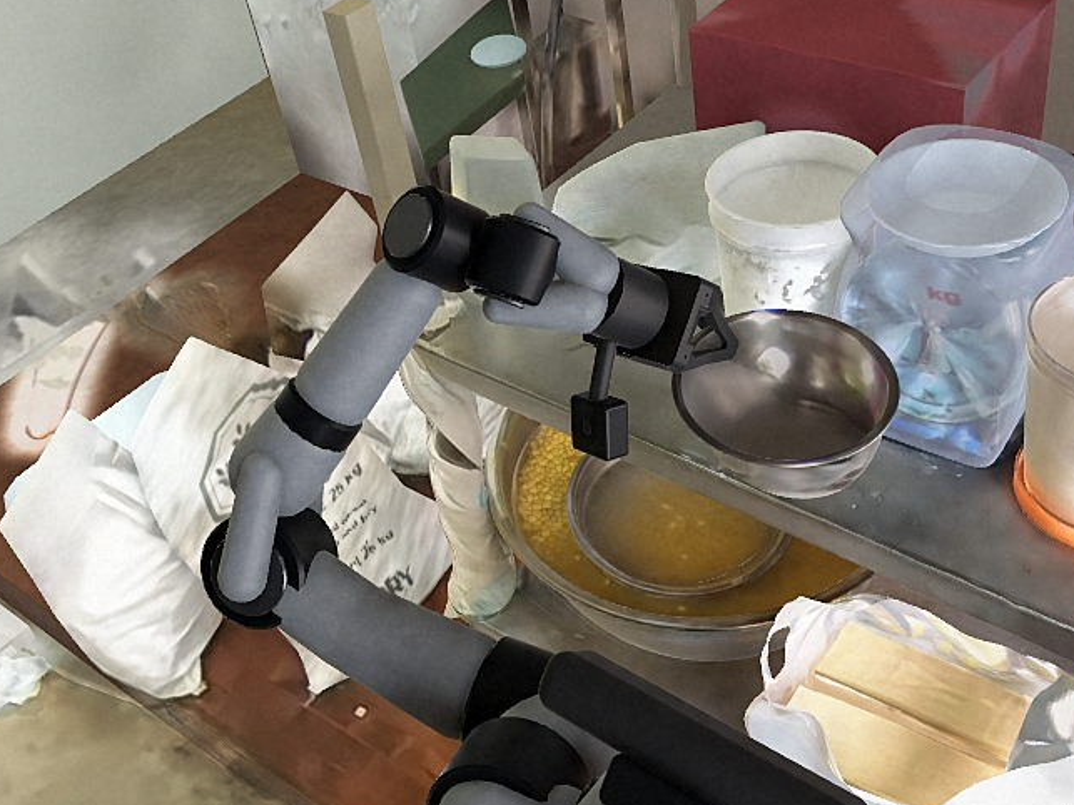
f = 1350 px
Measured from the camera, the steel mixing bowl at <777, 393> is 104 centimetres away.
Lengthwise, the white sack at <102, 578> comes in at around 52 centimetres.
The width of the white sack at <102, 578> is 23 centimetres.
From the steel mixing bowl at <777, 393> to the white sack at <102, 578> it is 163 centimetres.
